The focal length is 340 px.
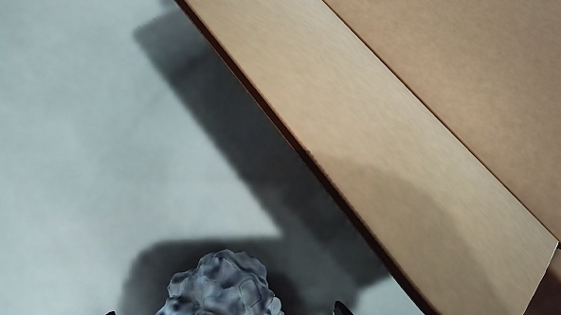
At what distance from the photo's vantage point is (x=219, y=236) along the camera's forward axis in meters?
0.13

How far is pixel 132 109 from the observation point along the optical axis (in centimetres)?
15.6

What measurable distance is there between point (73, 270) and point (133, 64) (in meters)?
0.10

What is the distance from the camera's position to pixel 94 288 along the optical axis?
0.389ft

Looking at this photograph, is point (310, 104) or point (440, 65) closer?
point (310, 104)

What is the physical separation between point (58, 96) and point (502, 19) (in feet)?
0.57

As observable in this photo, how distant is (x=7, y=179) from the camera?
137mm

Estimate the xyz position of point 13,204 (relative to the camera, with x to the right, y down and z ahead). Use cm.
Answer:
(-10.2, 1.8, 13.2)

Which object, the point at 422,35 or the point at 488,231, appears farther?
the point at 422,35

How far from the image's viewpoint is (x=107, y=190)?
13.6 centimetres

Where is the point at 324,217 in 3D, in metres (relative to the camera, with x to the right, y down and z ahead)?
(0.017, 0.024, 0.135)

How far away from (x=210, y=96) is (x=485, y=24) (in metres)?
0.11

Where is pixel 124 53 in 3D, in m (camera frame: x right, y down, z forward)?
(-0.077, -0.051, 0.171)

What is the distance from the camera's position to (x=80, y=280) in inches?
4.71

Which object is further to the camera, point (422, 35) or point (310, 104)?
point (422, 35)

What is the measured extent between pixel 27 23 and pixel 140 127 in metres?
0.09

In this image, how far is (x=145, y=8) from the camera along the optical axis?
187mm

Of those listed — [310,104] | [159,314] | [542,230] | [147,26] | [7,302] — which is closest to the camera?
[310,104]

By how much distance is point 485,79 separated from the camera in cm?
8.6

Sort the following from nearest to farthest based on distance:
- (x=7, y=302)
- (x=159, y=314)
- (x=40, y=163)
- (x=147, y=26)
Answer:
(x=159, y=314) < (x=7, y=302) < (x=40, y=163) < (x=147, y=26)

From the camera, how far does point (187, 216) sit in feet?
0.43

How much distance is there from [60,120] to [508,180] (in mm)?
166

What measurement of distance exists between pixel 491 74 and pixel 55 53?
185mm
